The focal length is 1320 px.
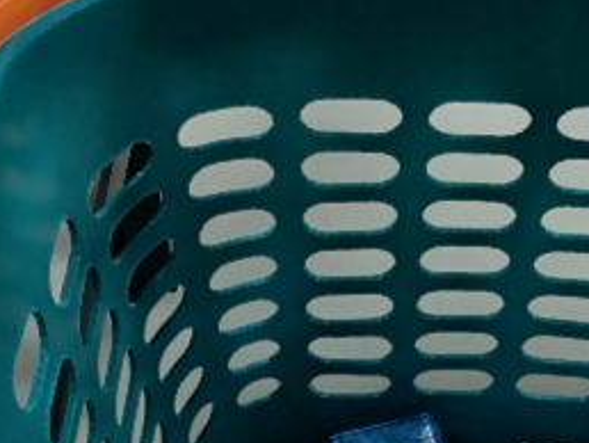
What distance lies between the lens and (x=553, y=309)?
1.581ft

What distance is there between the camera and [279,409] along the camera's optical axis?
1.423 ft

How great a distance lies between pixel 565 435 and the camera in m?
0.437

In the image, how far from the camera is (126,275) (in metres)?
0.346

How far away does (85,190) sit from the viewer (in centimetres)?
31.8

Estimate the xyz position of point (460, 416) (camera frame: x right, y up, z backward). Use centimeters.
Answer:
(5.5, -6.5, -43.6)

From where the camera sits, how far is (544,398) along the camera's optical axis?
426 millimetres

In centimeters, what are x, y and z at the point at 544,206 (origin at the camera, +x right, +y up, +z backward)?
(7.0, 0.4, -36.7)

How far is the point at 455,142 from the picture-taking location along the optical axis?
35.2 centimetres

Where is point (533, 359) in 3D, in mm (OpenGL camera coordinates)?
(76, -44, -414)

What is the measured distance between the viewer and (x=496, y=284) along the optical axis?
391 millimetres

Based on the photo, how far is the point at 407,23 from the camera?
32.4cm
